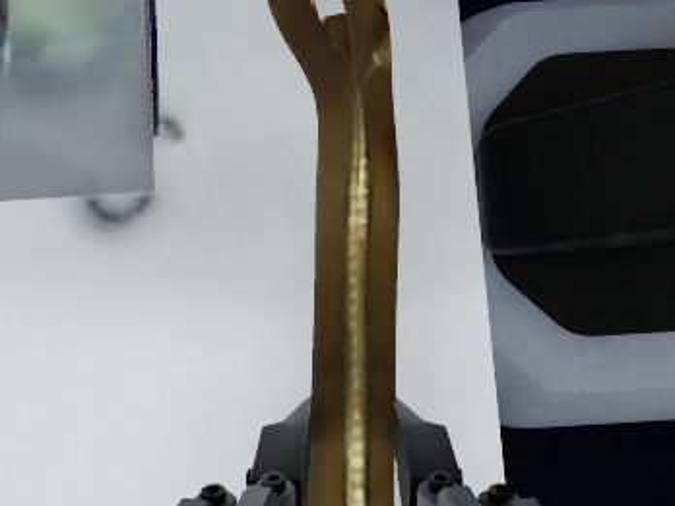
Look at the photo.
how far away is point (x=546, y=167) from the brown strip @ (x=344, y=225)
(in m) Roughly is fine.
About 0.47 m.
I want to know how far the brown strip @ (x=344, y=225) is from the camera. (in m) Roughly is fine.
About 0.21 m.
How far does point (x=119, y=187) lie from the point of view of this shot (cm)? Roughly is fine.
About 28 cm.
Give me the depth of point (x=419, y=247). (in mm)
About 273 mm.
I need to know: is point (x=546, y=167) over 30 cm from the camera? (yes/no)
Yes.
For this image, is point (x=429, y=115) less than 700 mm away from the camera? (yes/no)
Yes.
